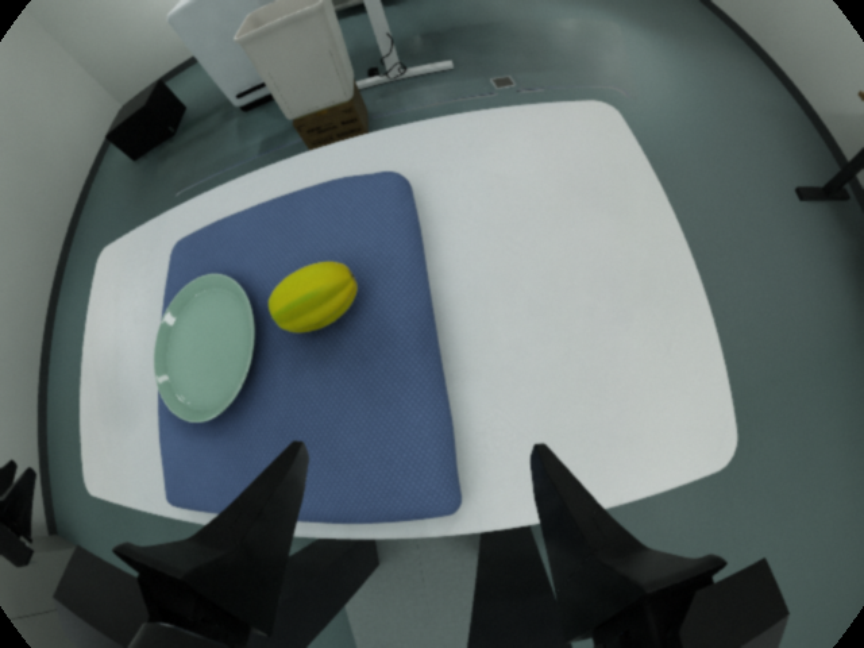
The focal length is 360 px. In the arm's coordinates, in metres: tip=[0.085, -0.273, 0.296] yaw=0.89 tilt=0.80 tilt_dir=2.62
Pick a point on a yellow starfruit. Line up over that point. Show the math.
Yellow starfruit: at (326, 286)
Spot straight below the gripper: (466, 429)
Offset right in the image ≈ -0.128 m
Offset up in the image ≈ 0.138 m
Image right, in the arm's axes = (cos(yaw), sin(yaw)) = (cos(0.89), sin(0.89)) = (0.629, 0.777)
Image up, in the arm's axes = (-sin(yaw), cos(yaw)) = (-0.777, 0.629)
Move = offset right · image right + offset up · image up = -0.128 · (0.629, 0.777) + 0.138 · (-0.777, 0.629) = (-0.188, -0.013) m
Target = tip + move = (0.085, -0.273) + (-0.188, -0.013) = (-0.103, -0.286) m
Distance to move = √((-0.188)² + (-0.013)²) = 0.188 m
Lined up to begin with (within 0.02 m)? 0.188 ≥ 0.02, so no
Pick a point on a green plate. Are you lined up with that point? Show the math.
Green plate: at (193, 335)
Spot straight below the gripper: (466, 429)
Offset right in the image ≈ -0.367 m
Offset up in the image ≈ 0.105 m
Image right, in the arm's axes = (cos(yaw), sin(yaw)) = (cos(0.89), sin(0.89)) = (0.629, 0.777)
Image up, in the arm's axes = (-sin(yaw), cos(yaw)) = (-0.777, 0.629)
Move = offset right · image right + offset up · image up = -0.367 · (0.629, 0.777) + 0.105 · (-0.777, 0.629) = (-0.312, -0.219) m
Target = tip + move = (0.085, -0.273) + (-0.312, -0.219) = (-0.227, -0.492) m
Distance to move = √((-0.312)² + (-0.219)²) = 0.381 m
Lined up (within 0.02 m)? 0.381 ≥ 0.02, so no
